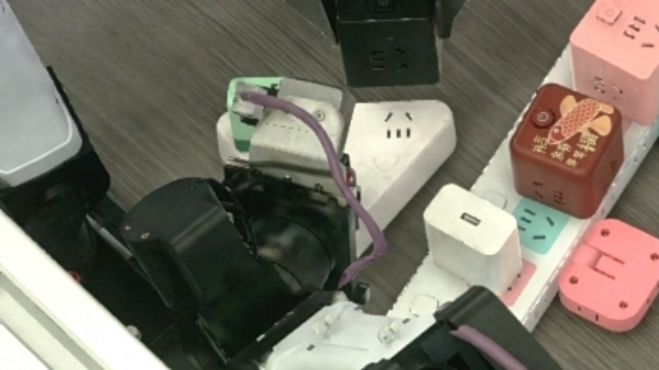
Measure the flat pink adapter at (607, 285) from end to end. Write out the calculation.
True span ≈ 6.7 cm
Edge pixels: (587, 318), (642, 231)
Span in the image = √((642 − 587)² + (318 − 231)²) = 103 px
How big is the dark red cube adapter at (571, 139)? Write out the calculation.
True span ≈ 7.5 cm
Edge pixels: (545, 204), (589, 97)
Span in the image = √((589 − 545)² + (204 − 97)²) = 116 px
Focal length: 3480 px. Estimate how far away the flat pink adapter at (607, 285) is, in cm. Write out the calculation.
Distance from the camera = focal length × true span ÷ span in the image = 3480 × 6.7 ÷ 103 = 226.4 cm
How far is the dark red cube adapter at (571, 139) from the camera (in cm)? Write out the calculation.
Distance from the camera = focal length × true span ÷ span in the image = 3480 × 7.5 ÷ 116 = 225.0 cm
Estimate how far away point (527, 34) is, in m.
2.293
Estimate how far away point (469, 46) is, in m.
2.291
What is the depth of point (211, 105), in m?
2.278
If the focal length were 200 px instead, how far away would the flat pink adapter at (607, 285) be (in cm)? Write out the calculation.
Distance from the camera = focal length × true span ÷ span in the image = 200 × 6.7 ÷ 103 = 13.0 cm
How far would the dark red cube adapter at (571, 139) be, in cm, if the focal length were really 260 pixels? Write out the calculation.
Distance from the camera = focal length × true span ÷ span in the image = 260 × 7.5 ÷ 116 = 16.8 cm
